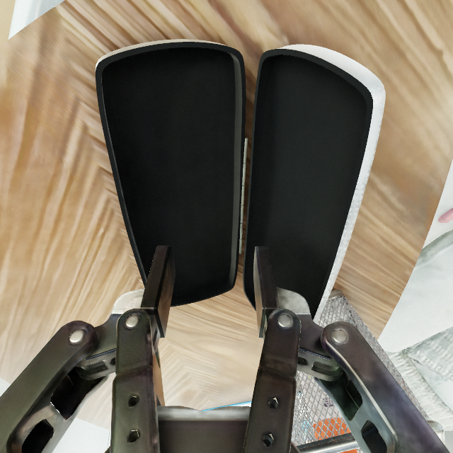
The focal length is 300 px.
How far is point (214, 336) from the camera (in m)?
0.288
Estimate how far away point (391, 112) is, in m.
0.157
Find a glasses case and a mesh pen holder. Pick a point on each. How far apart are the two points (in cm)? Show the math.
Glasses case: pixel (158, 156), depth ≈ 15.4 cm
Mesh pen holder: pixel (326, 444), depth ≈ 17.2 cm
Gap across the image ≈ 18.4 cm
Depth gap = 17.2 - 15.4 = 1.8 cm
Distance = √(gap across the image² + depth gap²) = √(18.4² + 1.8²) = 18.5 cm
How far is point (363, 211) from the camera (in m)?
0.201
